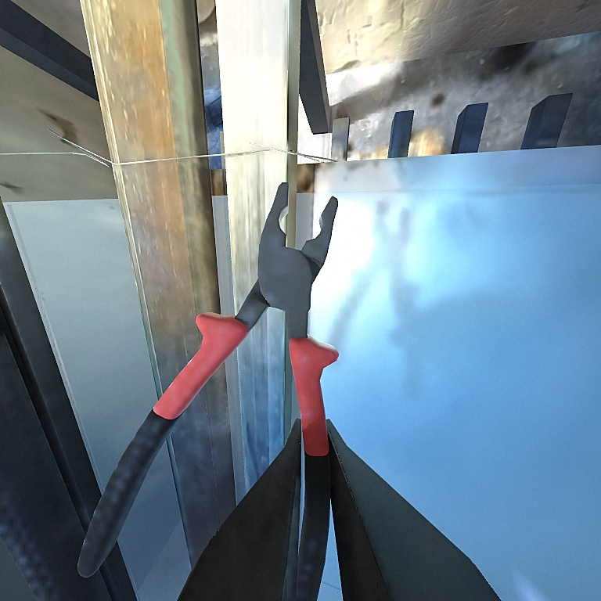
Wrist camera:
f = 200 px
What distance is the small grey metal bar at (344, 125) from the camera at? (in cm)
16.9 centimeters.
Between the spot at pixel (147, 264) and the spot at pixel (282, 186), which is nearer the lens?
The spot at pixel (282, 186).
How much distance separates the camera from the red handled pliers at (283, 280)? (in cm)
8.9 centimeters.
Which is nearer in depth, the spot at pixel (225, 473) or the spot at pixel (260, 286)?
The spot at pixel (260, 286).
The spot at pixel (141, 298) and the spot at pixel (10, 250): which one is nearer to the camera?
The spot at pixel (141, 298).
